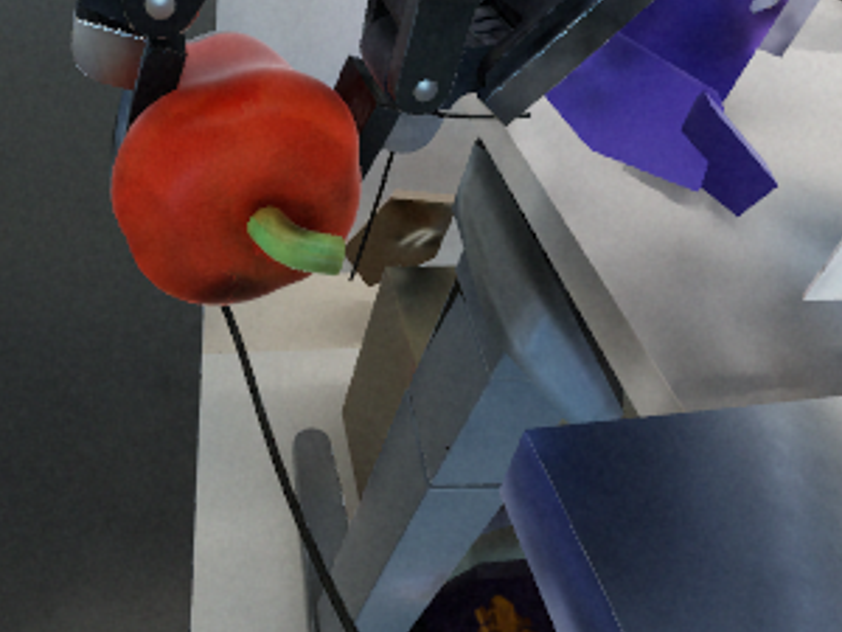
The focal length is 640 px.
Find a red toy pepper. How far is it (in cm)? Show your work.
Pixel: (197, 212)
Edge pixels: (172, 294), (315, 78)
Size in pixels = √((315 - 172)² + (294 - 78)²) = 259 px
True size ≈ 4.8 cm
Depth = focal length × true size / size in pixels = 640 × 4.8 / 259 = 11.9 cm
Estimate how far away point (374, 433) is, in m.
0.95
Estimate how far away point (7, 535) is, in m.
0.25
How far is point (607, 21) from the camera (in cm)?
12.2
